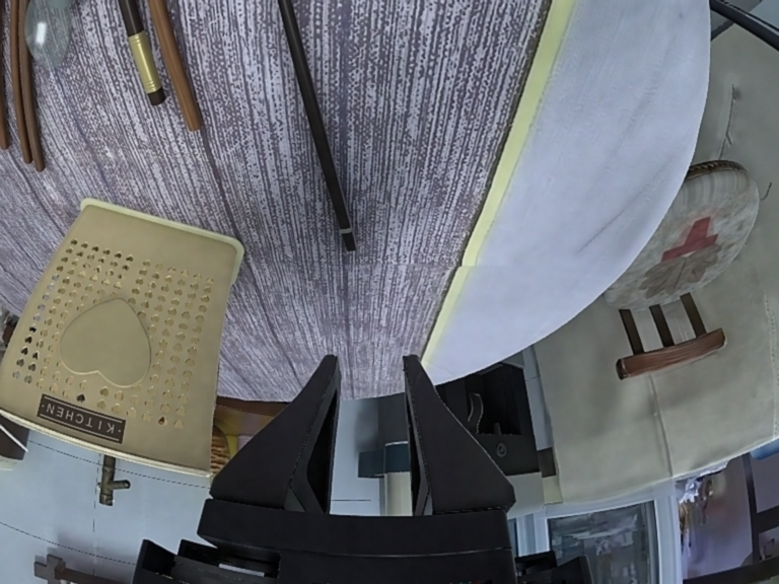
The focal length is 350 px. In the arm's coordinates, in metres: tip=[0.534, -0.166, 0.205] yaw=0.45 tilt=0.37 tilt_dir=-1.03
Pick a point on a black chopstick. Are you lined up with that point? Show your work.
Black chopstick: at (333, 184)
Going straight down, the gripper lands at: (371, 184)
Gap right in the image: about -0.021 m
Gap up in the image: about 0.007 m
Image right, in the arm's axes = (cos(yaw), sin(yaw)) = (cos(0.45), sin(0.45)) = (0.900, 0.435)
Image up, in the arm's axes = (-sin(yaw), cos(yaw)) = (-0.435, 0.900)
Move = gap right * image right + gap up * image up = -0.021 * (0.900, 0.435) + 0.007 * (-0.435, 0.900) = (-0.022, -0.003) m
Target = tip + move = (0.534, -0.166) + (-0.022, -0.003) = (0.512, -0.169) m
Length of the move = sqrt((-0.022)^2 + (-0.003)^2) = 0.022 m
Lined up (within 0.02 m)? 0.022 >= 0.02, so no
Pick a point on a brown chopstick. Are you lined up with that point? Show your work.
Brown chopstick: at (39, 151)
Going straight down, the gripper lands at: (371, 184)
Gap right in the image: about -0.217 m
Gap up in the image: about 0.072 m
Image right, in the arm's axes = (cos(yaw), sin(yaw)) = (cos(0.45), sin(0.45)) = (0.900, 0.435)
Image up, in the arm's axes = (-sin(yaw), cos(yaw)) = (-0.435, 0.900)
Move = gap right * image right + gap up * image up = -0.217 * (0.900, 0.435) + 0.072 * (-0.435, 0.900) = (-0.227, -0.030) m
Target = tip + move = (0.534, -0.166) + (-0.227, -0.030) = (0.307, -0.196) m
Length of the move = sqrt((-0.227)^2 + (-0.030)^2) = 0.229 m
Lined up (within 0.02 m)? 0.229 >= 0.02, so no
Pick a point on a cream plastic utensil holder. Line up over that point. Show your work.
Cream plastic utensil holder: at (160, 275)
Going straight down, the gripper lands at: (371, 184)
Gap right in the image: about -0.137 m
Gap up in the image: about -0.022 m
Image right, in the arm's axes = (cos(yaw), sin(yaw)) = (cos(0.45), sin(0.45)) = (0.900, 0.435)
Image up, in the arm's axes = (-sin(yaw), cos(yaw)) = (-0.435, 0.900)
Move = gap right * image right + gap up * image up = -0.137 * (0.900, 0.435) + (-0.022) * (-0.435, 0.900) = (-0.114, -0.079) m
Target = tip + move = (0.534, -0.166) + (-0.114, -0.079) = (0.420, -0.245) m
Length of the move = sqrt((-0.114)^2 + (-0.079)^2) = 0.139 m
Lined up before moving (within 0.02 m)? 0.139 >= 0.02, so no
